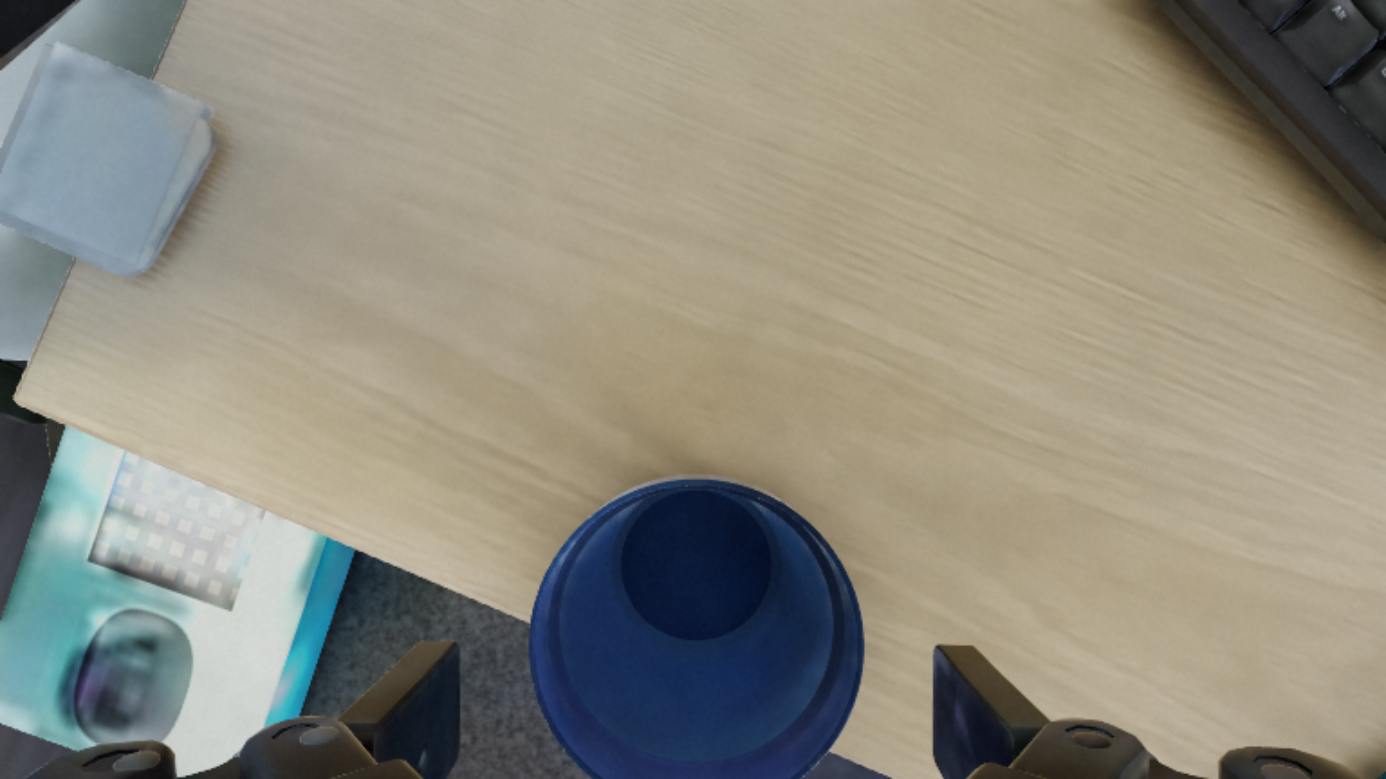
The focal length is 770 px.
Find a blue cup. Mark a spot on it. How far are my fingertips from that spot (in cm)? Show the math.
Where the fingertips would meet: at (695, 675), depth ≈ 15.4 cm
Blue cup: at (663, 639), depth ≈ 25.3 cm
Forward = object depth − fingertip depth = 25.3 − 15.4 = 9.9 cm
Right of the fingertips ≈ -1.0 cm
Down from the fingertips ≈ 2.5 cm
Total distance = √(forward² + right² + down²) = √(9.9² + (-1.0)² + 2.5²) = 10.3 cm
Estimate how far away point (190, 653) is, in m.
0.414
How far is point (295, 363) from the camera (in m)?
0.257
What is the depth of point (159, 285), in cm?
25.8
